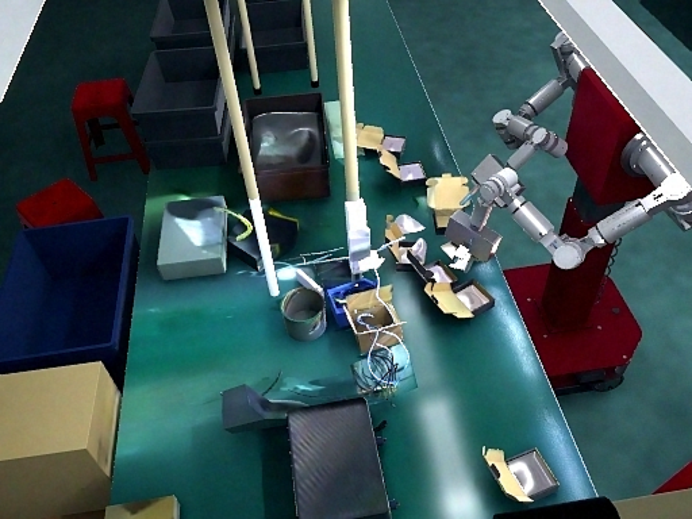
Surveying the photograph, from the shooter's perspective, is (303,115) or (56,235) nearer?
(56,235)

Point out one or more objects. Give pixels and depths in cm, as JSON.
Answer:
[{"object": "grey tub", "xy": [307, 306], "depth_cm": 190.5}, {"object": "cardboard box", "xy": [426, 277], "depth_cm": 183.3}, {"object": "grey rectangular box", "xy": [181, 227], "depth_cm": 209.1}]

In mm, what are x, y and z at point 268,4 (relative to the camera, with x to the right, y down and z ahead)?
(-380, -1247, 3086)

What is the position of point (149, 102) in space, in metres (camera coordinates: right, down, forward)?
(-0.754, -0.604, 2.416)

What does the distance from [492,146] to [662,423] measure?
1.81m

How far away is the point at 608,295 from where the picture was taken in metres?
2.44

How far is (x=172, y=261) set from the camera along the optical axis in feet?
6.52

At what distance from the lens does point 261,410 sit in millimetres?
1540

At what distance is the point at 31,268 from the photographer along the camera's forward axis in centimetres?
225.0

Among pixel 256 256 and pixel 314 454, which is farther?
pixel 256 256

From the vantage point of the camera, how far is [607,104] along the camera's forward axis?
1.67 metres

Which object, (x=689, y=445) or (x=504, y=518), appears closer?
(x=504, y=518)

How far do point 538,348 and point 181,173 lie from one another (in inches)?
58.56

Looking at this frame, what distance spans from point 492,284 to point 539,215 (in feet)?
1.34

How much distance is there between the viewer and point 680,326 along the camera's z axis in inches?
106.26

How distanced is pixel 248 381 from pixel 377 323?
41.0 cm

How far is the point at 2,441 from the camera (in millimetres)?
1522

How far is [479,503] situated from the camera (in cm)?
149.0
